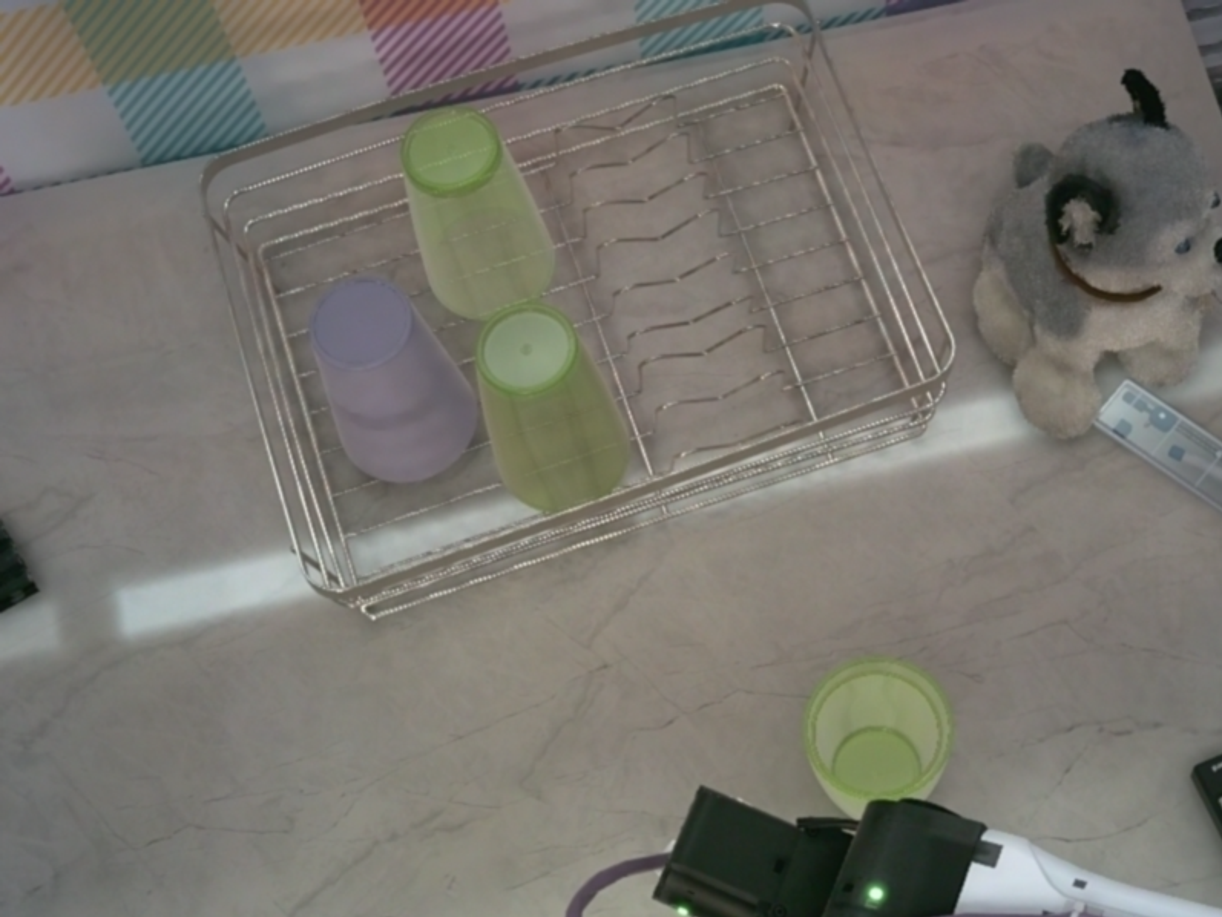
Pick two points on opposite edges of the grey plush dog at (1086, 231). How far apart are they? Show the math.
True size ≈ 18.1 cm
Edge pixels: (1039, 141), (1167, 387)
Apparent size = sqrt((1167 - 1039)^2 + (387 - 141)^2) = 277 px
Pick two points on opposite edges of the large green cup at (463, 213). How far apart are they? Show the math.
True size ≈ 7.3 cm
Edge pixels: (415, 232), (527, 188)
Apparent size = sqrt((527 - 415)^2 + (232 - 188)^2) = 120 px
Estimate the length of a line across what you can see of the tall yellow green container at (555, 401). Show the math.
True size ≈ 7.4 cm
Edge pixels: (486, 425), (606, 385)
Apparent size = sqrt((606 - 486)^2 + (425 - 385)^2) = 126 px
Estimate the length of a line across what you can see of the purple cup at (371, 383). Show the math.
True size ≈ 7.7 cm
Edge pixels: (328, 398), (450, 357)
Apparent size = sqrt((450 - 328)^2 + (398 - 357)^2) = 129 px
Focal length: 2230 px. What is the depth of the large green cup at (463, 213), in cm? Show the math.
Depth = focal length * true size / apparent size = 2230 * 7.3 / 120 = 135.7 cm
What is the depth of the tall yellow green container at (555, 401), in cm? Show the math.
Depth = focal length * true size / apparent size = 2230 * 7.4 / 126 = 131.0 cm
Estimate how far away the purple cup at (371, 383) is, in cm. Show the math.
Depth = focal length * true size / apparent size = 2230 * 7.7 / 129 = 133.1 cm
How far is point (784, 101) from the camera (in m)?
1.522
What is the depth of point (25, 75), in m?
1.431
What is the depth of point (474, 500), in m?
1.407
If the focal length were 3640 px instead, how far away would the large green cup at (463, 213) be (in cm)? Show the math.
Depth = focal length * true size / apparent size = 3640 * 7.3 / 120 = 221.4 cm
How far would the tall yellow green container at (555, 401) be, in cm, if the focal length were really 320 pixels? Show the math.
Depth = focal length * true size / apparent size = 320 * 7.4 / 126 = 18.8 cm
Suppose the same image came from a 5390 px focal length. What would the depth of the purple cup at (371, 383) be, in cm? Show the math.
Depth = focal length * true size / apparent size = 5390 * 7.7 / 129 = 321.7 cm
